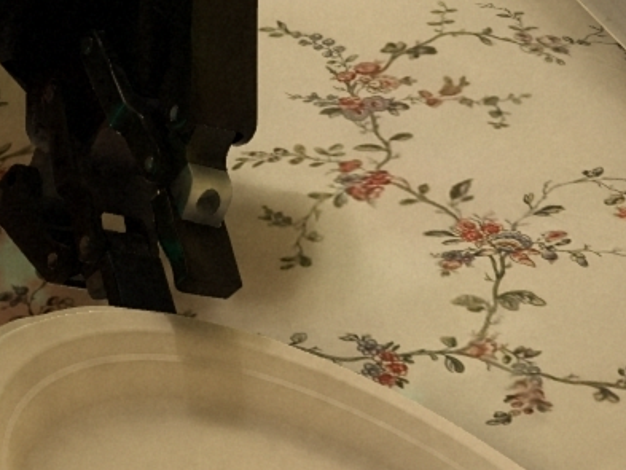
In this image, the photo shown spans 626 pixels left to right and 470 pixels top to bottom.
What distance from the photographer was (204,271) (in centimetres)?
69.9

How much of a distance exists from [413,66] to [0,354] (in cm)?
36.1

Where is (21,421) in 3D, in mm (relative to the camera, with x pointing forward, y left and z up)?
(623, 81, -52)

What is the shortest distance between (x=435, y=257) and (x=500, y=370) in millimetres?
73

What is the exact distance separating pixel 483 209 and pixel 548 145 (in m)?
0.05

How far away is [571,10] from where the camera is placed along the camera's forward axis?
1.01m

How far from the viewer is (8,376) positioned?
62.6cm

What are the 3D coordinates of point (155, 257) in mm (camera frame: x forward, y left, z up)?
(744, 52, -7)

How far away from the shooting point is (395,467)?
722mm

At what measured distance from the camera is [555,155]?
90.4 cm

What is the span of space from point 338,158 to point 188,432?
23.5cm

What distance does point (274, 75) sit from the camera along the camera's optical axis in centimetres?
94.8

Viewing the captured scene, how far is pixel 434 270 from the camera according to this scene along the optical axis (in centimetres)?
83.8

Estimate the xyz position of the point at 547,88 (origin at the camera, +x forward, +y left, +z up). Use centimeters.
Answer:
(94.5, -9.8, 6.2)

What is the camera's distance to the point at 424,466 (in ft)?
2.37

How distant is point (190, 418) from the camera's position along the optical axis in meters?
0.69
